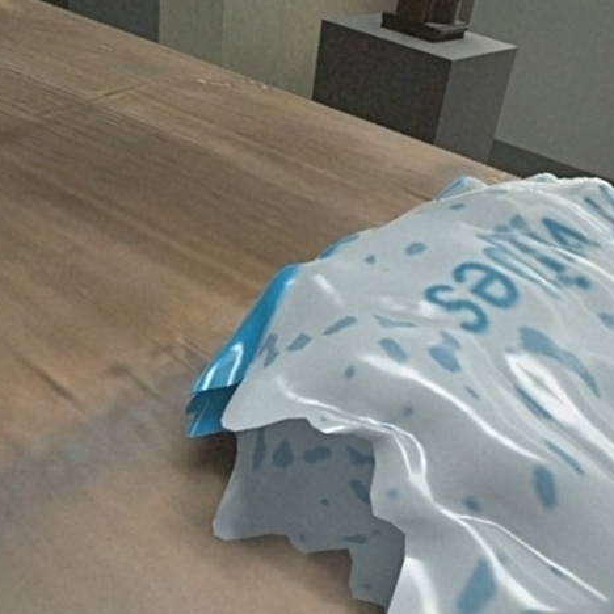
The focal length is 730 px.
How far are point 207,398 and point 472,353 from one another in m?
0.063

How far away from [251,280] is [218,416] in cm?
9.0

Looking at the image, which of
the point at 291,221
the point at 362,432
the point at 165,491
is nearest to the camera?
the point at 362,432

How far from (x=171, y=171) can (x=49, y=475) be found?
0.187m

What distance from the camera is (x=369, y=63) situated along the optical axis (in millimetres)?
675

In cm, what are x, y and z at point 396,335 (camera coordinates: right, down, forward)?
(2.0, 0.6, 15.9)

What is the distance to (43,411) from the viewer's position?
0.189m

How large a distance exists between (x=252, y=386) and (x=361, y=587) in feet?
0.158

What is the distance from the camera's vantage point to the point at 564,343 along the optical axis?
166mm

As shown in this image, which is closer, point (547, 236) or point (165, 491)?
point (165, 491)

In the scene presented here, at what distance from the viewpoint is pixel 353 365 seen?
0.153 m

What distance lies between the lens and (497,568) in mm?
128

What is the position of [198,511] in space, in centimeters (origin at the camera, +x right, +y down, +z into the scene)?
(-2.4, 4.6, 16.6)

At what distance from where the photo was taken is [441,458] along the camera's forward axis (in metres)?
0.142

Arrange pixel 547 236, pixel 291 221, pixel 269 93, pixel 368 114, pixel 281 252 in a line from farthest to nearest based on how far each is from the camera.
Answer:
pixel 368 114, pixel 269 93, pixel 291 221, pixel 281 252, pixel 547 236

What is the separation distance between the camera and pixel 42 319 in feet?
0.731

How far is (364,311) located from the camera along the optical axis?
0.170m

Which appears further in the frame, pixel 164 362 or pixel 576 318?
pixel 164 362

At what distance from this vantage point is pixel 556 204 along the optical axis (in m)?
0.217

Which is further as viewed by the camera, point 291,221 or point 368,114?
point 368,114

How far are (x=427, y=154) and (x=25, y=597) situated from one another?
31.5 centimetres

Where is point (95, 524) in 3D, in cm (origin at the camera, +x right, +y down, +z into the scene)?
(-4.5, 4.7, 16.0)

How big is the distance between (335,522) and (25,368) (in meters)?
0.095
